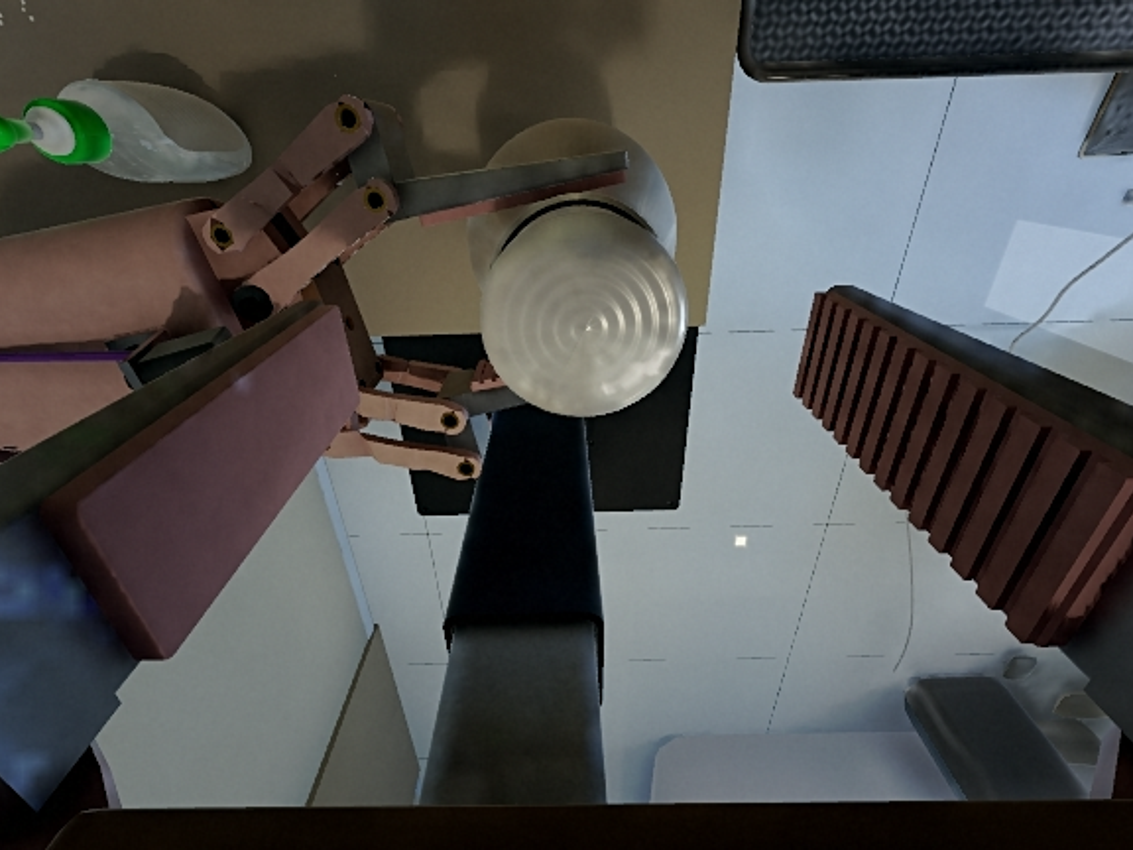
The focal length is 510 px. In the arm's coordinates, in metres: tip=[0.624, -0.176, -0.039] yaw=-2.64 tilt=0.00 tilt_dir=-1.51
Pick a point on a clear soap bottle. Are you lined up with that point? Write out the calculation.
Clear soap bottle: pixel (176, 140)
Going straight down, the gripper lands at: (571, 315)
Offset right in the image ≈ -0.223 m
Offset up in the image ≈ 0.039 m
Image right, in the arm's axes = (cos(yaw), sin(yaw)) = (cos(-2.64), sin(-2.64)) = (-0.877, -0.481)
Image up, in the arm's axes = (-sin(yaw), cos(yaw)) = (0.481, -0.877)
Move = offset right · image right + offset up · image up = -0.223 · (-0.877, -0.481) + 0.039 · (0.481, -0.877) = (0.214, 0.073) m
Target = tip + move = (0.624, -0.176) + (0.214, 0.073) = (0.838, -0.103) m
Distance to move = √(0.214² + 0.073²) = 0.226 m
Lined up (within 0.02 m)? 0.226 ≥ 0.02, so no
